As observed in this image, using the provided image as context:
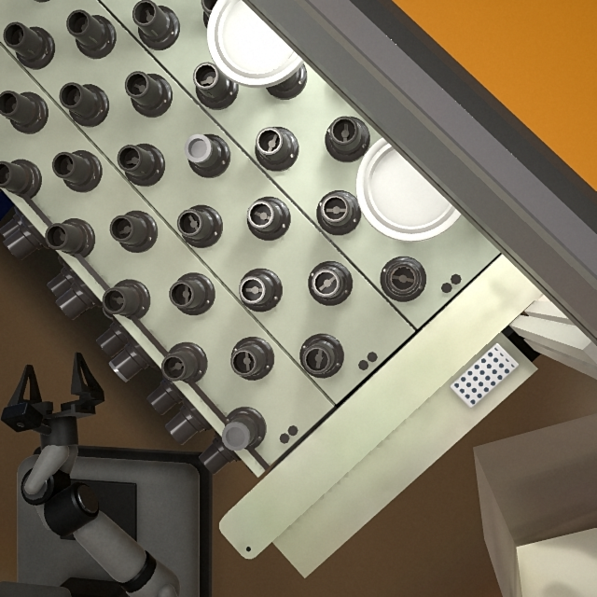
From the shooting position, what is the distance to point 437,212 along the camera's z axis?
62.9 cm

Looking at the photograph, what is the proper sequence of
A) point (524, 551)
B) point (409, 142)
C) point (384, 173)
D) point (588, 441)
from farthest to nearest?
point (588, 441)
point (524, 551)
point (384, 173)
point (409, 142)

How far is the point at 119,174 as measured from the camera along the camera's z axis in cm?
84.7

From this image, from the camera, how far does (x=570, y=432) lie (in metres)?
1.342

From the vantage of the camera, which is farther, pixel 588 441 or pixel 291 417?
pixel 588 441

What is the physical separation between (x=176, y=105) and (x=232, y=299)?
0.282 m

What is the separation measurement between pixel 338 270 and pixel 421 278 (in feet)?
0.351

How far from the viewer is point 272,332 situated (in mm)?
810

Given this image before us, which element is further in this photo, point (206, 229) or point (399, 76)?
point (206, 229)

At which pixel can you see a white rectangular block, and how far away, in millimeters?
(476, 391), 753 millimeters

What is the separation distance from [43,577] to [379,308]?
121.5 centimetres

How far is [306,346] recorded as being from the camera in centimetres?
79.1

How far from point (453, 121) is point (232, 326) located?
0.483 m

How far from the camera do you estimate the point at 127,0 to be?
841mm

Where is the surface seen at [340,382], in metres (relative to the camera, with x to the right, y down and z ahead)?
(0.057, 0.113, 0.795)

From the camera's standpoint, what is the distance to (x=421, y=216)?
63.3 centimetres

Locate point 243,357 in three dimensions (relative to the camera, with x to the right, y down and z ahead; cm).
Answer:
(-7.3, 7.9, 79.3)

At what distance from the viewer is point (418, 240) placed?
62.7 centimetres
